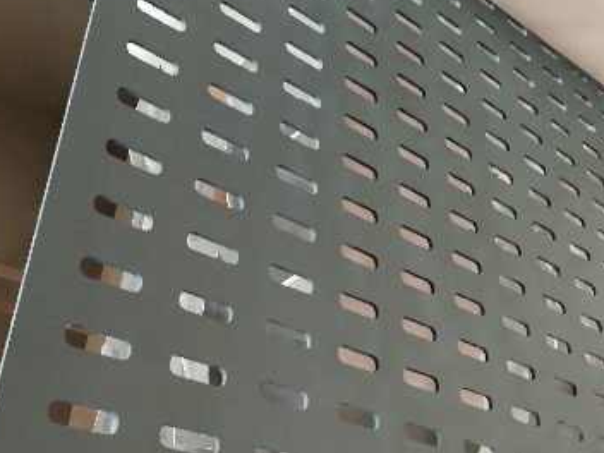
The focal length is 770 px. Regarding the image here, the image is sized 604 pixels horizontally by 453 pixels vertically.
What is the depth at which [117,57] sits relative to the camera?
199 millimetres

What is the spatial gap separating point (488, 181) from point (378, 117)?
0.06 m

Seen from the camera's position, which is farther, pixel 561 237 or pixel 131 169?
pixel 561 237

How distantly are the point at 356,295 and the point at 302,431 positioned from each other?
0.05 meters

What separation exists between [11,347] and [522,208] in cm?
20.2

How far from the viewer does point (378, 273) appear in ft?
0.74

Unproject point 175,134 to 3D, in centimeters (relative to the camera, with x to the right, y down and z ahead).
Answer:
(-3.2, -2.3, 20.0)

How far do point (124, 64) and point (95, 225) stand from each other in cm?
4.8

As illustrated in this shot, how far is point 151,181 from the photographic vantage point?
0.620 ft

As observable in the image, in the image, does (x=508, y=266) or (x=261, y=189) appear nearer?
(x=261, y=189)

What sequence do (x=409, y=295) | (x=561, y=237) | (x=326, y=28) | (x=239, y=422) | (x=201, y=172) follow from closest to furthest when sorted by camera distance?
(x=239, y=422)
(x=201, y=172)
(x=409, y=295)
(x=326, y=28)
(x=561, y=237)

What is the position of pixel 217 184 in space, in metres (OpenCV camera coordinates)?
(-0.022, -0.011, 0.201)

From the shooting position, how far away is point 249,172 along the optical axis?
21.0 centimetres

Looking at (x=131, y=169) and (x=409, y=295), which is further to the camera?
(x=409, y=295)

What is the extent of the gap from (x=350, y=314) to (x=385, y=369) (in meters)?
0.02

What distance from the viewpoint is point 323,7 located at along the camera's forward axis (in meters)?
0.27

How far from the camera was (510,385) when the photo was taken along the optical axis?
9.51 inches

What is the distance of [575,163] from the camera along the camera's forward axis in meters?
0.34

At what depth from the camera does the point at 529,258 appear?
0.28 metres

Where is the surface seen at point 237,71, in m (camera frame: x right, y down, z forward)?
(-0.018, -0.044, 0.225)

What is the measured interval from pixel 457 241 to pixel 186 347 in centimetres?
11.6

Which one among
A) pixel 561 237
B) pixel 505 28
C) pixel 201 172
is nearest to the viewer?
pixel 201 172

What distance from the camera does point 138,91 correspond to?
0.651ft
